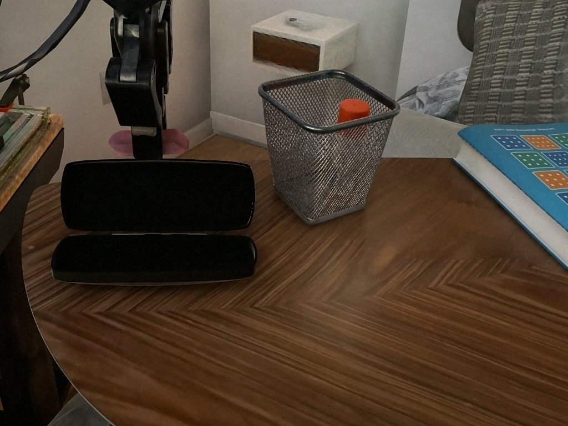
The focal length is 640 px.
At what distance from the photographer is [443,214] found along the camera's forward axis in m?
0.61

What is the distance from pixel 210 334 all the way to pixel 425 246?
218 millimetres

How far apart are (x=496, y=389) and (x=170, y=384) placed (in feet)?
0.74

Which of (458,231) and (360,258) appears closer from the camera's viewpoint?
(360,258)

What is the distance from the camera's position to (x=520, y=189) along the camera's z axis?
0.60m

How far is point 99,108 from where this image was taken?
230.5 cm

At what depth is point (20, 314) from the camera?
116.1cm

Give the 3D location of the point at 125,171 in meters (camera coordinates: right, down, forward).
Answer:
(-0.133, -0.035, 0.533)

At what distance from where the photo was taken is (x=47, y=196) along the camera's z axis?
58.8 centimetres

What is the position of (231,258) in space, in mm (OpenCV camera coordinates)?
(-43, 38, 525)

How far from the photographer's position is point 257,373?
43.8 cm

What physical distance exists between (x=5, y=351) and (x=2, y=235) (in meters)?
0.27

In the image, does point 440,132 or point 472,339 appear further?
point 440,132

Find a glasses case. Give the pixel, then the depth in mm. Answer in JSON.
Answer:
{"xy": [129, 196], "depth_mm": 539}

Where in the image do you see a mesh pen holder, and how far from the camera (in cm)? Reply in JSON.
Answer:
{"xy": [313, 207], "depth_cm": 56.5}

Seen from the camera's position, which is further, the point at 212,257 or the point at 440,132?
the point at 440,132

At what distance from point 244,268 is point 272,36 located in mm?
1945

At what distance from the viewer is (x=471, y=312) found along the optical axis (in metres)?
0.50

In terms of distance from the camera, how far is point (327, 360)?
1.483ft
